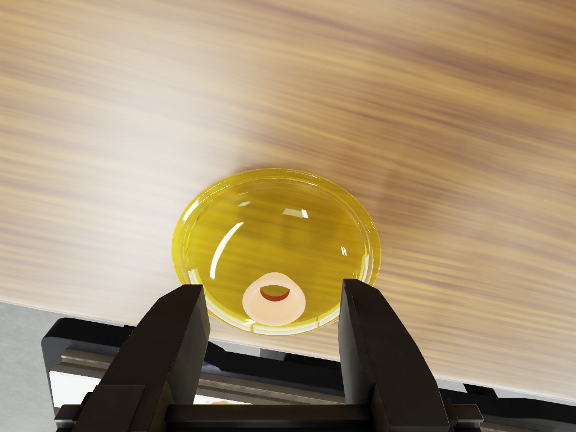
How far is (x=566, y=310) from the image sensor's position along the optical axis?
156 millimetres

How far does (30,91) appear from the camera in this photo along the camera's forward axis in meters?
0.106

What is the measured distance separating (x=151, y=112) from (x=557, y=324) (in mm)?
208

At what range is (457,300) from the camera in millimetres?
153

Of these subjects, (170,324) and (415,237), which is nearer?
(170,324)

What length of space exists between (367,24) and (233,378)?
0.247 metres

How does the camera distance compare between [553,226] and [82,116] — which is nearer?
[82,116]

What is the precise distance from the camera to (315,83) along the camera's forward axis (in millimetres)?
104

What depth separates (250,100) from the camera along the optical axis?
0.107m

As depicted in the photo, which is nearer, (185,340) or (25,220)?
(185,340)

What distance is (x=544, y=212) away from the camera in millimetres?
128

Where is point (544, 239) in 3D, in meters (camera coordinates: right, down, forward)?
(0.107, 0.010, 0.135)

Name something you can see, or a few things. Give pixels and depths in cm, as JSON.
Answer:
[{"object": "clear yellow pot lid", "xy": [305, 250], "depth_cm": 11.8}]

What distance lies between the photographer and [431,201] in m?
0.126

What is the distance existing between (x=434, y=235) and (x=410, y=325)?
0.054m

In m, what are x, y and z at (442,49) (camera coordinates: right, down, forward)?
(0.047, -0.051, 0.099)

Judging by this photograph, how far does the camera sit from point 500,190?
12.3 cm

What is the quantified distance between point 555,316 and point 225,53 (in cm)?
18.9
